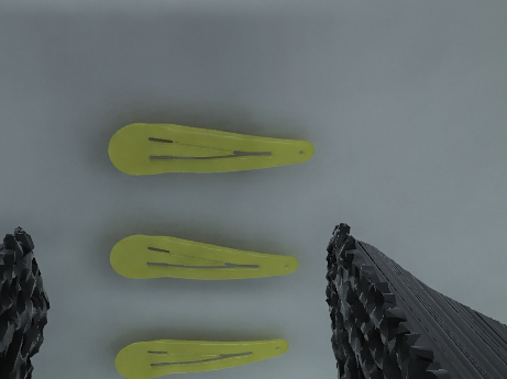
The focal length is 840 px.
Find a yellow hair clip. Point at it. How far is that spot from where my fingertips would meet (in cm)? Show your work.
Where the fingertips would meet: pixel (187, 266), depth ≈ 14.5 cm
Yellow hair clip: pixel (206, 142), depth ≈ 18.2 cm
Forward = object depth − fingertip depth = 18.2 − 14.5 = 3.7 cm
Right of the fingertips ≈ 0.2 cm
Down from the fingertips ≈ -2.4 cm
Straight-line distance = √(forward² + right² + down²) = √(3.7² + 0.2² + (-2.4)²) = 4.4 cm
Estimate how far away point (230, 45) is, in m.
0.175
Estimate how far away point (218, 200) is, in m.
0.196
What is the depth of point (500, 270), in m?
0.205
